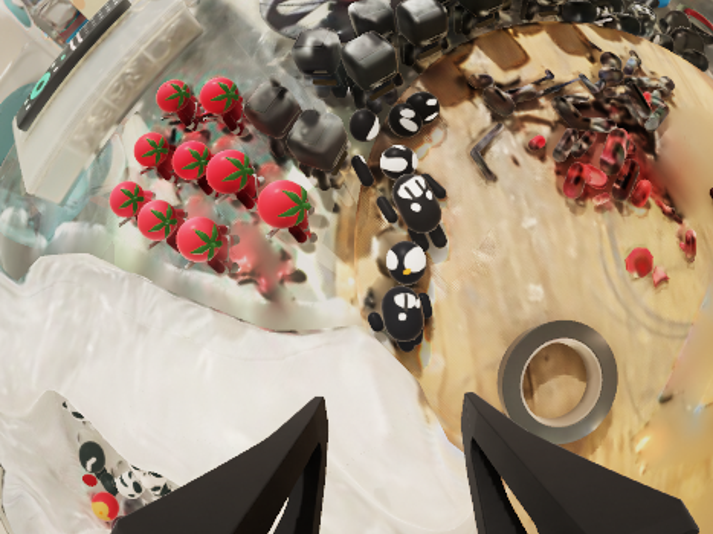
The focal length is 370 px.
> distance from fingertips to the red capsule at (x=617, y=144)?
7.5 inches.
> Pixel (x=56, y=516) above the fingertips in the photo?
No.
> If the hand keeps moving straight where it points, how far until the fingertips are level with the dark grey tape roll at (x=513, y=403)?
1.5 inches.
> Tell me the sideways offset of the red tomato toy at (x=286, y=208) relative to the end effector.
Left by 2.0 inches.
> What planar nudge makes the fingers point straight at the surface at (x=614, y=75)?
Right by 6.0 inches; up by 5.3 inches.
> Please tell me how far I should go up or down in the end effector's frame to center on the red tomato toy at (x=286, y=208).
Up by 1.8 inches.
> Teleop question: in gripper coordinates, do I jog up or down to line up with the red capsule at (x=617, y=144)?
Up.
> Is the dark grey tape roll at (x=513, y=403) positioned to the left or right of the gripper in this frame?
Right.
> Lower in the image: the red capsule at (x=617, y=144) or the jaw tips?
The jaw tips.
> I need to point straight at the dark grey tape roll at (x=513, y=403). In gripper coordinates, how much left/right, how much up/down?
Right by 2.2 inches; down by 1.3 inches.
